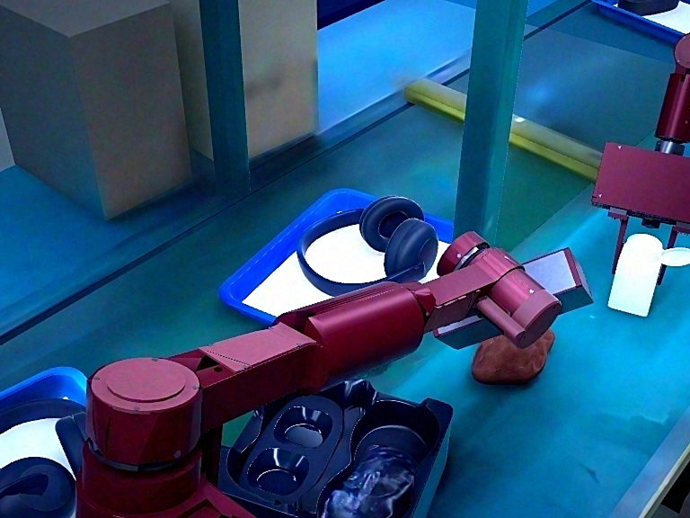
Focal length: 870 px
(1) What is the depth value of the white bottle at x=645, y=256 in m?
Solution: Roughly 1.131 m.
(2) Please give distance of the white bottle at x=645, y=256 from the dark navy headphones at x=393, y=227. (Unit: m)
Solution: Roughly 0.354 m.
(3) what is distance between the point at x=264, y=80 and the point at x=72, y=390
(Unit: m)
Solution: Roughly 0.647 m.
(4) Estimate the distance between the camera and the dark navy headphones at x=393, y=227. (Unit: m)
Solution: Roughly 1.280 m.
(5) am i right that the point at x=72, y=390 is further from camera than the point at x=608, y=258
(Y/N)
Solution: N.
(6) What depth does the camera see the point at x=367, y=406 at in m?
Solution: Roughly 0.956 m.
